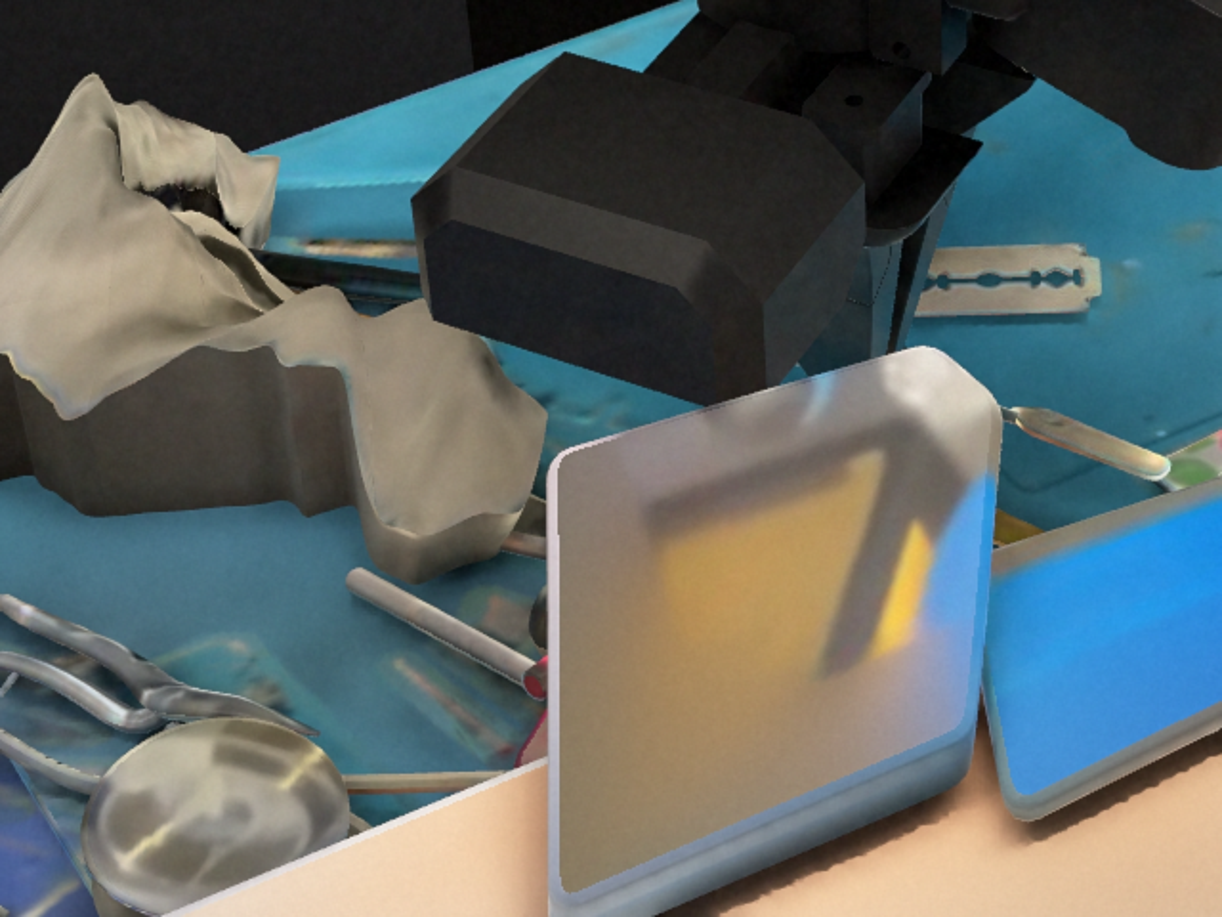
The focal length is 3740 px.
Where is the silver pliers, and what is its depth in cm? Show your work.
Pixel: (159, 688)
Endpoints: (130, 733), (158, 668)
Size in pixels = √((158 - 130)² + (733 - 668)²) = 71 px
Physical size ≈ 1.3 cm
Distance = focal length · physical size / size in pixels = 3740 · 1.3 / 71 = 68.5 cm
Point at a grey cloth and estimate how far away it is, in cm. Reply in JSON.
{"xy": [434, 474], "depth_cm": 65.9}
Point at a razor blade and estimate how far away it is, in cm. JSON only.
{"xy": [1012, 264], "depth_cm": 72.3}
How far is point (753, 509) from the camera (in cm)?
46.6
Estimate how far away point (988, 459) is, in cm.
47.2
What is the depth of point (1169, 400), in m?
0.692
